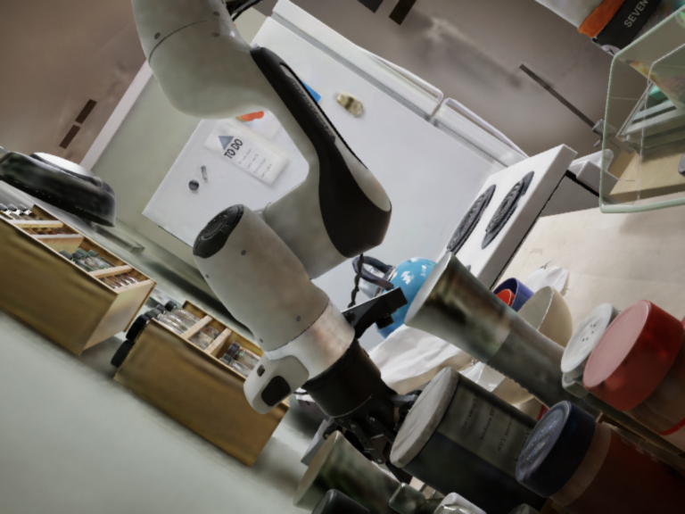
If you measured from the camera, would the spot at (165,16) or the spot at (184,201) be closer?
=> the spot at (165,16)
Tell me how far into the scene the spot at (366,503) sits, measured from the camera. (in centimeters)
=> 70.3 centimetres
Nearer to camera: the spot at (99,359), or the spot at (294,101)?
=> the spot at (294,101)
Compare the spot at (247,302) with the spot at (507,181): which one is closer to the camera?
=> the spot at (247,302)
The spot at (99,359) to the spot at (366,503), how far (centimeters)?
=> 78.2 centimetres
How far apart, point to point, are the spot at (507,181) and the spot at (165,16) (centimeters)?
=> 128.5 centimetres
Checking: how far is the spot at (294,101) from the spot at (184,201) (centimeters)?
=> 178.8 centimetres
